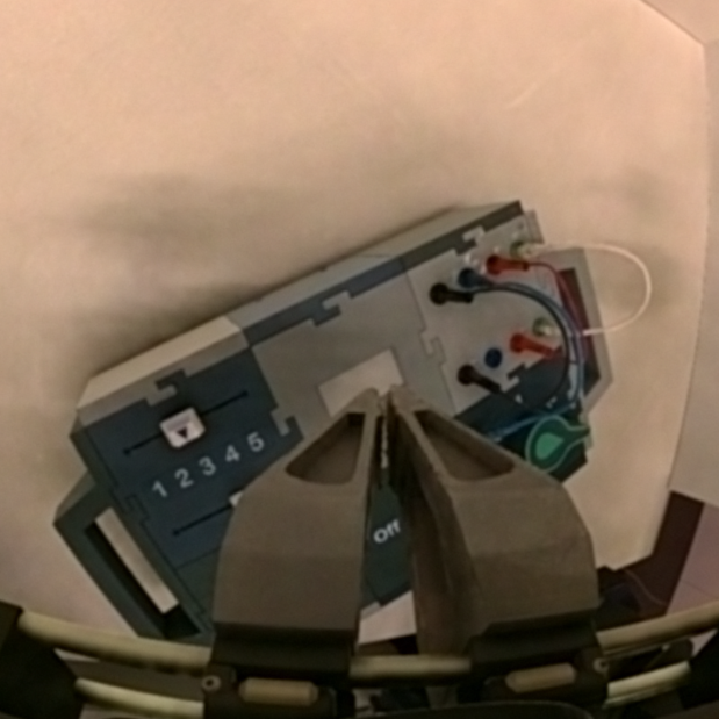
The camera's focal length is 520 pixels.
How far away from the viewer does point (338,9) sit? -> 13.1 inches.
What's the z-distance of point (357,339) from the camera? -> 11.6 inches.
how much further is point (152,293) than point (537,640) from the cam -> 10.3 inches.
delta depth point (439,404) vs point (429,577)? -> 8.5 inches.
